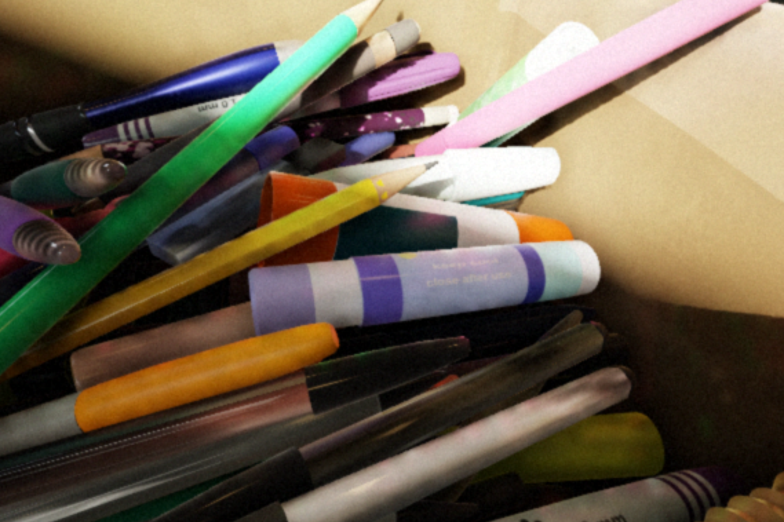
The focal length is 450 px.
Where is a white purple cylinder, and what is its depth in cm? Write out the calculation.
Location: (420, 277)
Edges: (422, 252), (428, 317)
Span in pixels = sqrt((428 - 422)**2 + (317 - 252)**2) = 65 px
Real span ~ 1.7 cm
Distance from the camera = focal length * real span / span in pixels = 450 * 1.7 / 65 = 11.8 cm
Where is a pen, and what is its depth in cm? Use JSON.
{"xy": [44, 460], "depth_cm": 7.4}
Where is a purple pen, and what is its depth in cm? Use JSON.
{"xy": [36, 243], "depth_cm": 8.1}
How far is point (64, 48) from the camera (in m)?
0.147
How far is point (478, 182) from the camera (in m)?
0.149
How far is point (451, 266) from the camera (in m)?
0.116
